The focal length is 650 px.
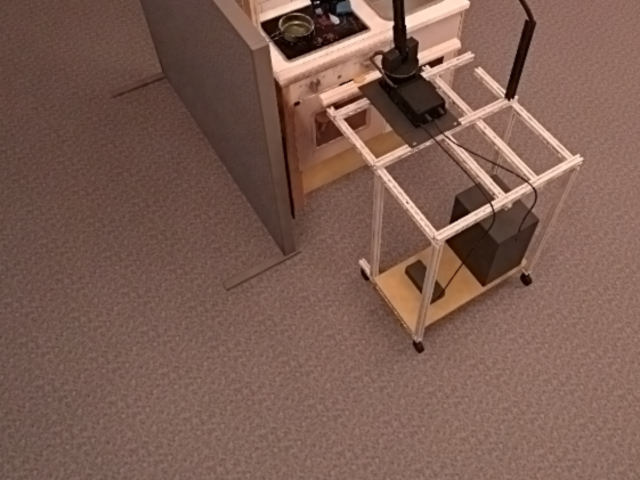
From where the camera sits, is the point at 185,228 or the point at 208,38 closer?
the point at 208,38

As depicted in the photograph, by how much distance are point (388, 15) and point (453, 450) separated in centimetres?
132.8

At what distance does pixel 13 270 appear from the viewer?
2.223 metres

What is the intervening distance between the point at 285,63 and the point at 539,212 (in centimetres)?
107.4

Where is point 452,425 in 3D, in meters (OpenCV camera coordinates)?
(0.387, 0.540, 1.877)

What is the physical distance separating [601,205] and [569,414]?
80.6 cm

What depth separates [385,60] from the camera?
1.610 m

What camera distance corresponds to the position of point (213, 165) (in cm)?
243.1

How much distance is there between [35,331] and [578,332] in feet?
5.578

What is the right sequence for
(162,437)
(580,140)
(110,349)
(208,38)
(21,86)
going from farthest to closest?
(21,86) → (580,140) → (110,349) → (162,437) → (208,38)

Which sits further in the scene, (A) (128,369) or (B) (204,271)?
(B) (204,271)

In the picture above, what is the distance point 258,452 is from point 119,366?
19.89 inches

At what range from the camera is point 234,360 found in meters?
2.018

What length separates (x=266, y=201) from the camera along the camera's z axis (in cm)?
205.0

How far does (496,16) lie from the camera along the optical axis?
284.8cm

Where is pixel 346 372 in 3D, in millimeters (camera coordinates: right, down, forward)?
(82, 400, 1980)

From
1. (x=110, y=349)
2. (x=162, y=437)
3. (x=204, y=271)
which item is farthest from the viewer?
(x=204, y=271)

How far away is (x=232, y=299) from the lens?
2.131 meters

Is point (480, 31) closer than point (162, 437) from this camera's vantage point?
No

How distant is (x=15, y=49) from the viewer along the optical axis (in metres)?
2.804

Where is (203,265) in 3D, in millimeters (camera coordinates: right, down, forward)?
(-383, 81, 2204)

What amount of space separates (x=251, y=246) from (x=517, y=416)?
101.7 centimetres

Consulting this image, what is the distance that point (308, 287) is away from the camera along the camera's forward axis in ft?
7.024
